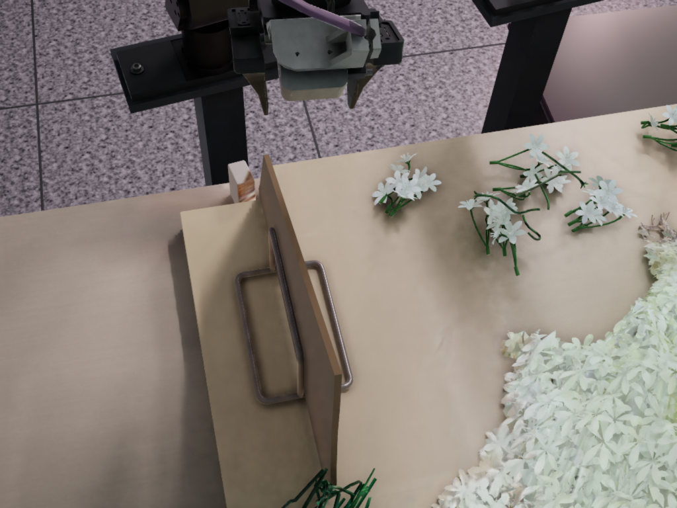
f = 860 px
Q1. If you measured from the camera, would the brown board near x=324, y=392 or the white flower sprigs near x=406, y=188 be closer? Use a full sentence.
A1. Looking at the brown board near x=324, y=392 and the white flower sprigs near x=406, y=188, the camera sits closer to the brown board.

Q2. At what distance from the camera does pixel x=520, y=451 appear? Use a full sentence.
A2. From where the picture was taken, pixel x=520, y=451 is about 77 centimeters away.

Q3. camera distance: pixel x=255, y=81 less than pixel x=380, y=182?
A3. yep

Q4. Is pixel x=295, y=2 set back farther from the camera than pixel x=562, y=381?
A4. nope

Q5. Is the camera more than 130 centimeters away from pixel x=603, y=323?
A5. nope

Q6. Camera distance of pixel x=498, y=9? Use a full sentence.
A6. From where the picture was taken, pixel x=498, y=9 is about 107 centimeters away.

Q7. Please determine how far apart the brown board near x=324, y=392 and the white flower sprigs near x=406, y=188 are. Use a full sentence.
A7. distance from the brown board near x=324, y=392 to the white flower sprigs near x=406, y=188 is roughly 33 centimeters

